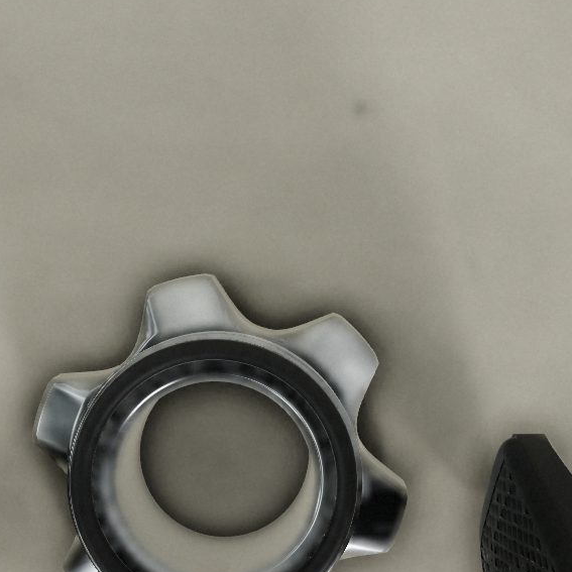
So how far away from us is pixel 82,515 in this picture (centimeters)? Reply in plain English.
In camera coordinates, pixel 82,515 has a depth of 9.4 centimeters.
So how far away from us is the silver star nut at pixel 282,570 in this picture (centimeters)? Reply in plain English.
In camera coordinates, the silver star nut at pixel 282,570 has a depth of 9.6 centimeters.
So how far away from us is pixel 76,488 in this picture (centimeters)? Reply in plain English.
In camera coordinates, pixel 76,488 has a depth of 9.4 centimeters.
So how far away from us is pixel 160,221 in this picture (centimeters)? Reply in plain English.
In camera coordinates, pixel 160,221 has a depth of 11.3 centimeters.
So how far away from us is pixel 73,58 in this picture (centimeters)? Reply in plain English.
In camera coordinates, pixel 73,58 has a depth of 11.3 centimeters.
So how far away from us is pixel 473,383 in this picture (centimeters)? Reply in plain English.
In camera coordinates, pixel 473,383 has a depth of 11.3 centimeters.
